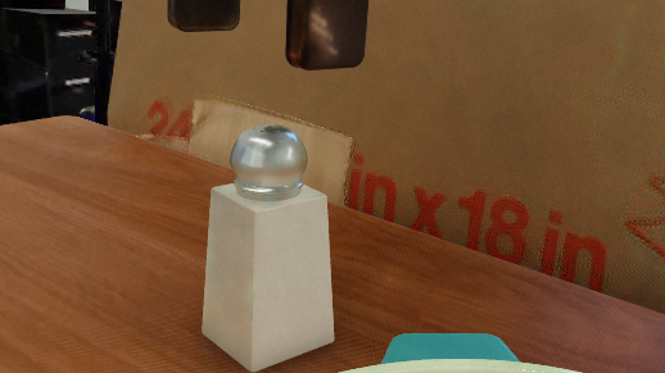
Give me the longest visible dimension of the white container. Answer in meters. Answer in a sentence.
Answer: It measures roughly 0.082 m.
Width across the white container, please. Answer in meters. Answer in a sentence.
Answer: I'd say 0.043 m.
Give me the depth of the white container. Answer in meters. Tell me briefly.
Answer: About 0.267 m.
